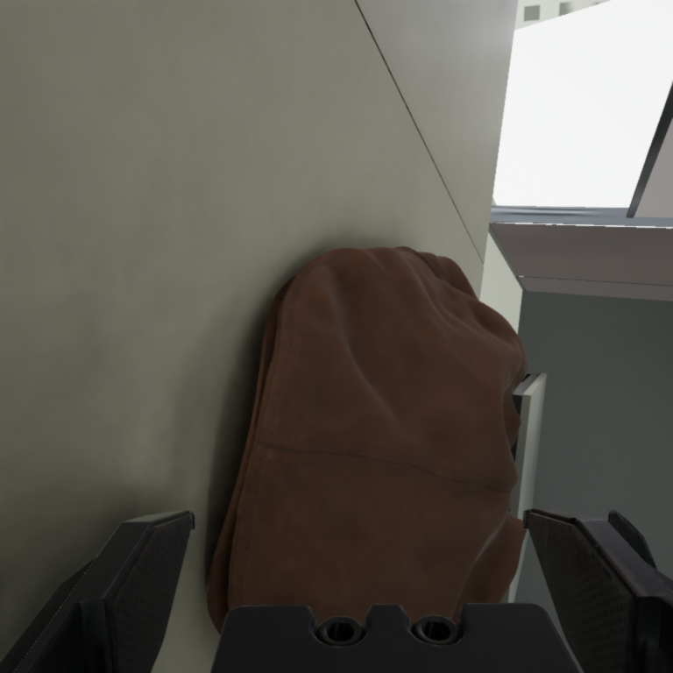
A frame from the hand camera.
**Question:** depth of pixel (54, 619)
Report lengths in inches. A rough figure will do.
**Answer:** 3 inches.

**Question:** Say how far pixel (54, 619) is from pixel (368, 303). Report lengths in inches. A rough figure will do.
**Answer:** 6 inches.

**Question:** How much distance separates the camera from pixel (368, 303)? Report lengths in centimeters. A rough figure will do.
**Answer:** 21 centimeters.

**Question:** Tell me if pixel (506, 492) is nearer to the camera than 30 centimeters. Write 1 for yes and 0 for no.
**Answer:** 1

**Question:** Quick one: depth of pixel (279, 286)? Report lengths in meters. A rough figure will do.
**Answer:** 0.20 meters.

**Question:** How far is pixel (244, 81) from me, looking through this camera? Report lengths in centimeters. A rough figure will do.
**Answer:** 17 centimeters.

